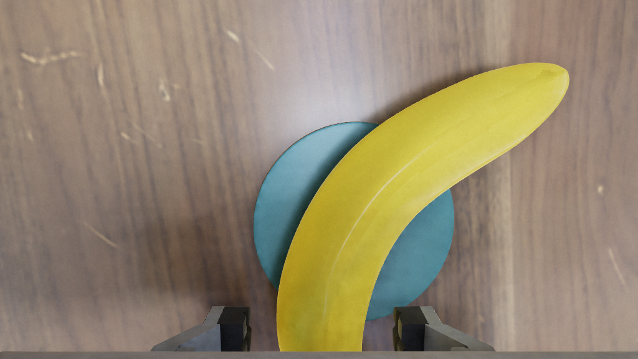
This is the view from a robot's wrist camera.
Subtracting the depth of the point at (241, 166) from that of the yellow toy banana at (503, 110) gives -0.031m.
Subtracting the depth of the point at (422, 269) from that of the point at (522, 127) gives -0.038m.
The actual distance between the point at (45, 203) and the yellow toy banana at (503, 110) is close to 0.177m.
